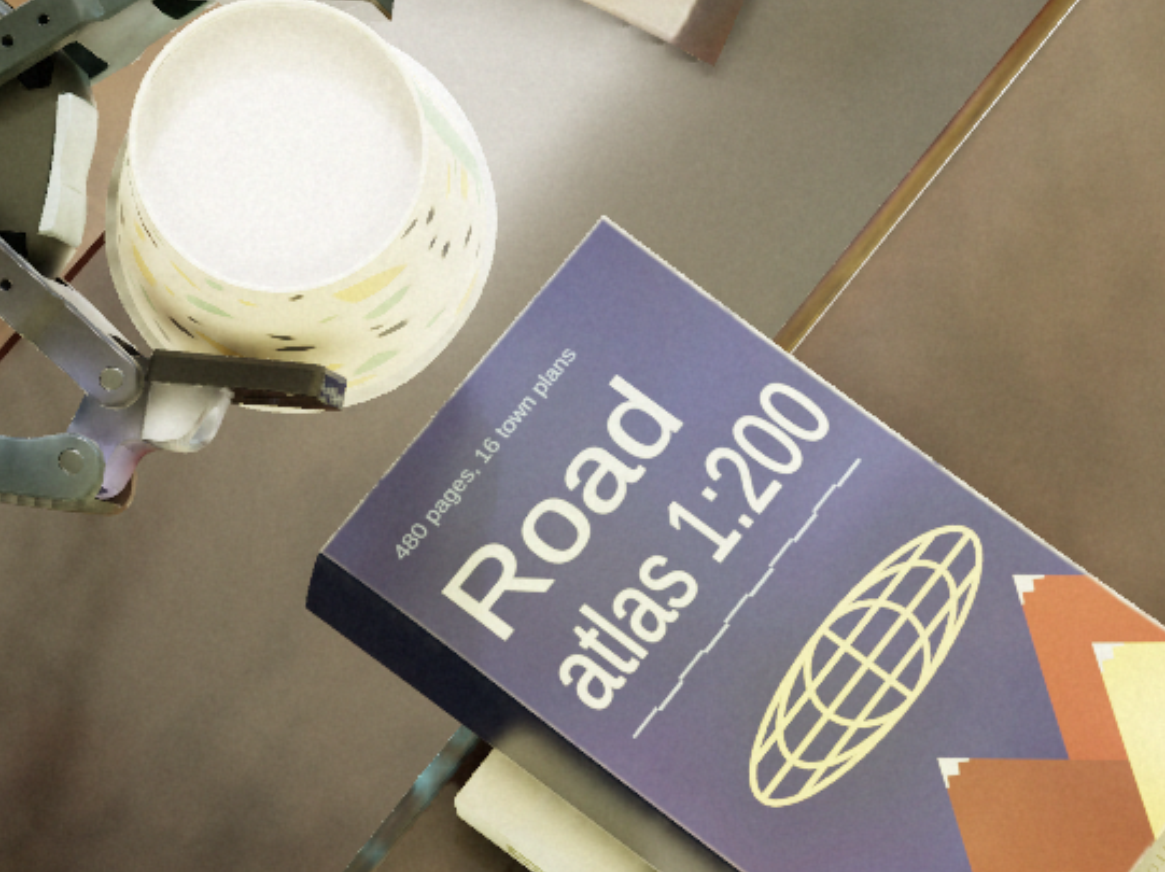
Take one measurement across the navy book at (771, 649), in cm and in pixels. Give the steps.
Actual span: about 11.5 cm
Edge pixels: (627, 847), (917, 450)
Apparent span = sqrt((917 - 627)^2 + (847 - 450)^2) = 492 px
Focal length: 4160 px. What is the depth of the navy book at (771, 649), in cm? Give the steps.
Depth = focal length * actual span / apparent span = 4160 * 11.5 / 492 = 97.2 cm
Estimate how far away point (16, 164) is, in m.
0.884
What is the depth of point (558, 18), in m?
1.352
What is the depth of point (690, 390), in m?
0.976
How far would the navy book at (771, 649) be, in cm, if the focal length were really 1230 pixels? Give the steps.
Depth = focal length * actual span / apparent span = 1230 * 11.5 / 492 = 28.8 cm
